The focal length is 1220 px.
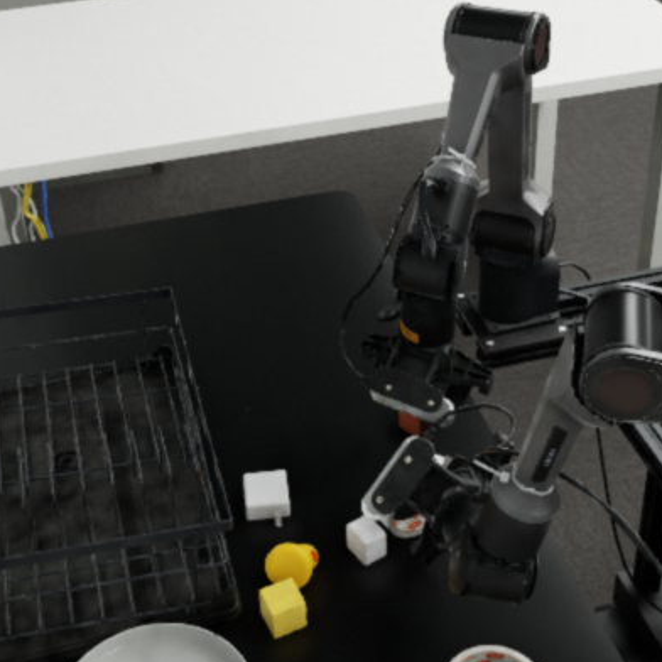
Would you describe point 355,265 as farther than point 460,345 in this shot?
No

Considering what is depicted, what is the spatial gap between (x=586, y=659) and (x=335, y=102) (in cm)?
117.5

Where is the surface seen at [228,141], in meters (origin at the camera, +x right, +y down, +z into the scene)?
(-0.169, -0.314, 1.998)

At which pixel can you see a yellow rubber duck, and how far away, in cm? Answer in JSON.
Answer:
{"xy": [298, 559], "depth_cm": 122.2}

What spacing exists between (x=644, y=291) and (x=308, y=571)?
48.8cm

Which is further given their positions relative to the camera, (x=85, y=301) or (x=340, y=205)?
(x=340, y=205)

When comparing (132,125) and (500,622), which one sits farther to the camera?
(132,125)

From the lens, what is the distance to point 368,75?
2.15m

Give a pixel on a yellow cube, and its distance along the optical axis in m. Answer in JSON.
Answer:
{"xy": [277, 598], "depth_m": 1.184}

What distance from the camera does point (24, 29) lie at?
2.39m

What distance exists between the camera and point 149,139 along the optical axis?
6.525ft

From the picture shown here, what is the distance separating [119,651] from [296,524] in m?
0.23

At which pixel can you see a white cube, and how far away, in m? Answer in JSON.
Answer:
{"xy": [362, 531], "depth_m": 1.251}

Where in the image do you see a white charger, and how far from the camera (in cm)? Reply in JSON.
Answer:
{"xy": [265, 485], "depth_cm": 132.5}

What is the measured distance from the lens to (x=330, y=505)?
1.33 metres

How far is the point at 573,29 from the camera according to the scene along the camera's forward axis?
89.86 inches

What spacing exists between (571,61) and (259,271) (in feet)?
2.67

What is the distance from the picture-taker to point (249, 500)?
1.31m

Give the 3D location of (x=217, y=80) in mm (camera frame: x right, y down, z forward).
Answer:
(-205, -450, 2162)

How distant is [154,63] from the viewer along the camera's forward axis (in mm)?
2232

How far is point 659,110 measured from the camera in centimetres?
226.9
